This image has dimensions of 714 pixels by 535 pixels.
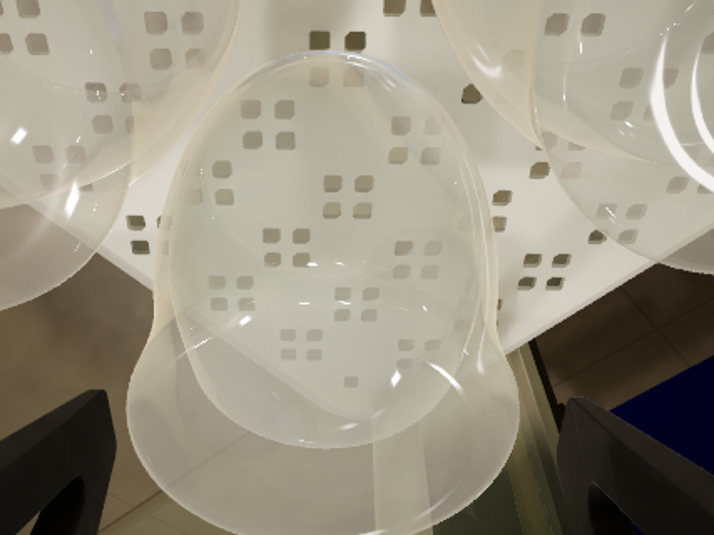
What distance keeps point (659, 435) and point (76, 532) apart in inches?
28.74

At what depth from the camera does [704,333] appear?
130.5 cm

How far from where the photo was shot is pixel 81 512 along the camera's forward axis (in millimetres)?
103

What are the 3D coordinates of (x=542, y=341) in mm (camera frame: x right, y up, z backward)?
(361, -145, -1309)

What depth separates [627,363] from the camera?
134.9 centimetres

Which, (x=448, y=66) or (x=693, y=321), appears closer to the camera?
(x=448, y=66)

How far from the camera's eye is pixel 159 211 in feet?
0.57

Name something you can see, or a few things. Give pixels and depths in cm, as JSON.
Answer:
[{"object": "clear glass", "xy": [266, 301], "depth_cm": 8.5}]

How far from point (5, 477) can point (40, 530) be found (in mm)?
25

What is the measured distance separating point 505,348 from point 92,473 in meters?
0.13

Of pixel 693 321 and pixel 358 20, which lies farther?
pixel 693 321

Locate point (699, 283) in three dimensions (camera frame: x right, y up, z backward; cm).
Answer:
(62.3, -2.9, -123.1)

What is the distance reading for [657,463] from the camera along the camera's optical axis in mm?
87

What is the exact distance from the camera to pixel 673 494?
0.267 ft

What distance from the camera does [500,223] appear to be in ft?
0.74

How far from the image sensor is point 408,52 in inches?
5.94

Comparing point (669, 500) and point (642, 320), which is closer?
point (669, 500)

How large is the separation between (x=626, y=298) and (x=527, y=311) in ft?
3.75
